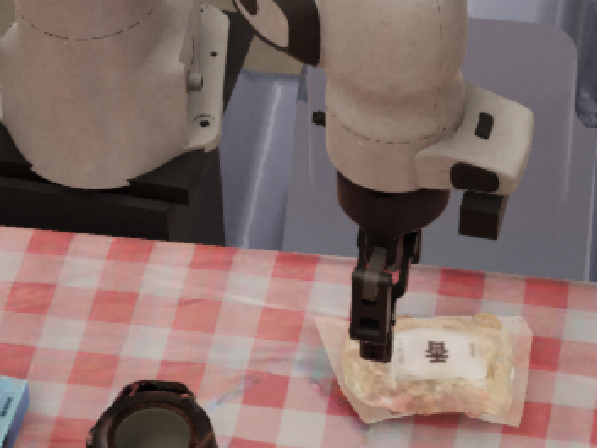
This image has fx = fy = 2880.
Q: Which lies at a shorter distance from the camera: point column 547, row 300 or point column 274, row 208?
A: point column 547, row 300
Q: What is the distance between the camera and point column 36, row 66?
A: about 2.14m
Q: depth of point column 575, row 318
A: about 2.10m
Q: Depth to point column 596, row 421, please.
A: about 2.03m
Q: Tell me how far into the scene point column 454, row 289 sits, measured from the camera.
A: about 2.12m
